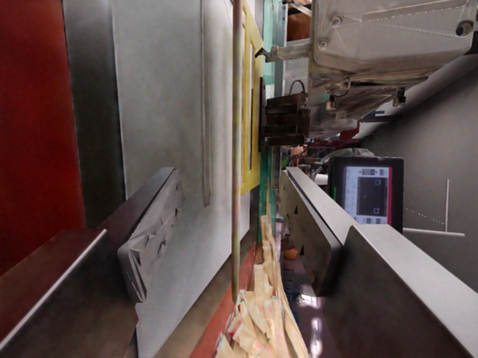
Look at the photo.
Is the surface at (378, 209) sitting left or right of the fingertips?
right
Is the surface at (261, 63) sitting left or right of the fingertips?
right
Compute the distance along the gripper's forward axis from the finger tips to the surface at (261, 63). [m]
Around 0.315 meters to go.
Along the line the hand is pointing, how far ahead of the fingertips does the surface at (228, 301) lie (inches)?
5.5 inches or so.
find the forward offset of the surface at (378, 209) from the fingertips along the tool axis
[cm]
25.7 centimeters forward.
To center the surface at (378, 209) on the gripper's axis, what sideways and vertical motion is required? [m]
Move the gripper 0.307 meters right and 0.194 meters down.
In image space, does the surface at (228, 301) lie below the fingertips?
Yes.
